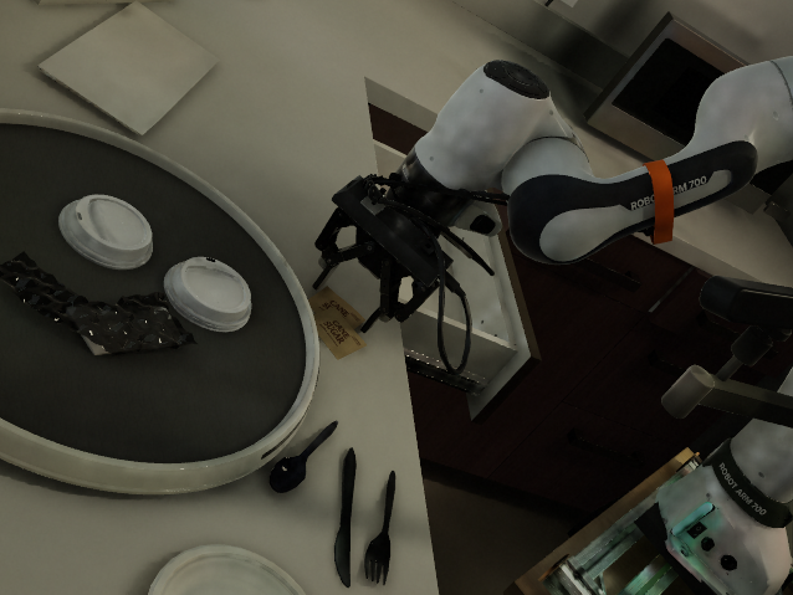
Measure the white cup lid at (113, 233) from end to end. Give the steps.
Actual span ≈ 9.1 cm
Opposite edges: (63, 208), (151, 252)
Apparent span = √((151 - 63)² + (252 - 208)²) = 98 px
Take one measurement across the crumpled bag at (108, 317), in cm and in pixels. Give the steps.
Actual span ≈ 16.4 cm
Opposite edges: (11, 288), (194, 344)
Apparent span = √((194 - 11)² + (344 - 288)²) = 191 px
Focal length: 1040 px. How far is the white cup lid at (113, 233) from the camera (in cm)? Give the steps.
Distance = focal length · actual span / apparent span = 1040 · 9.1 / 98 = 96.6 cm
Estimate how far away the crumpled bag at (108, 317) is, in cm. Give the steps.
Distance = focal length · actual span / apparent span = 1040 · 16.4 / 191 = 89.3 cm
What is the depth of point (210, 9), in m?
1.557
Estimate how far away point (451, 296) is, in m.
1.687
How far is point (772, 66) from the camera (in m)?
1.093
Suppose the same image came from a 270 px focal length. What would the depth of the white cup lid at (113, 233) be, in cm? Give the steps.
Distance = focal length · actual span / apparent span = 270 · 9.1 / 98 = 25.1 cm
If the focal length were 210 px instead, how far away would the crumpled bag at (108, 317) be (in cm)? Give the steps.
Distance = focal length · actual span / apparent span = 210 · 16.4 / 191 = 18.0 cm
